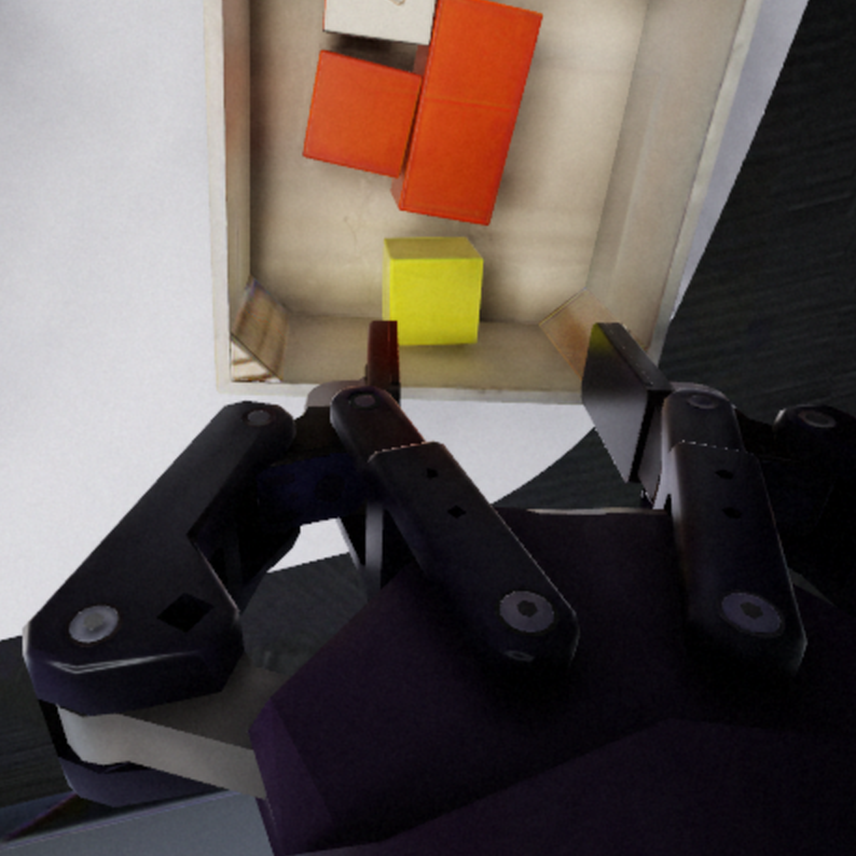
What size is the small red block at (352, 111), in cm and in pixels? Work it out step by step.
True size: about 2.9 cm
Edges: (311, 102), (411, 125)
Size in pixels = sqrt((411 - 311)^2 + (125 - 102)^2) = 103 px
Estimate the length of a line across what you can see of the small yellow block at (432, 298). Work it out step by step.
True size: about 3.8 cm
Edges: (432, 236), (432, 344)
Size in pixels = 344 - 236 = 108 px
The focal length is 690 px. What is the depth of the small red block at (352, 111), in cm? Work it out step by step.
Depth = focal length * true size / size in pixels = 690 * 2.9 / 103 = 19.4 cm
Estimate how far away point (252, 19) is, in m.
0.206
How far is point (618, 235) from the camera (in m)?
0.228
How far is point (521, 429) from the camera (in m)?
0.286
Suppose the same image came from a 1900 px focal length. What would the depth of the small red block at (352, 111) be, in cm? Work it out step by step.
Depth = focal length * true size / size in pixels = 1900 * 2.9 / 103 = 53.5 cm
